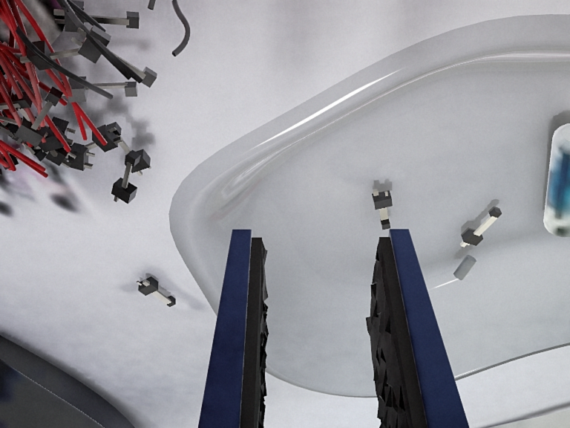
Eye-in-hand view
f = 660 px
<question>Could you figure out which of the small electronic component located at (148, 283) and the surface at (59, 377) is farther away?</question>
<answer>the surface at (59, 377)</answer>
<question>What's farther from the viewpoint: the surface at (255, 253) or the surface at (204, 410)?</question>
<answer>the surface at (255, 253)</answer>
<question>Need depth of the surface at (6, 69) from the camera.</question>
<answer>0.15 m</answer>
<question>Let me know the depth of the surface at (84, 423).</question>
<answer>0.28 m</answer>
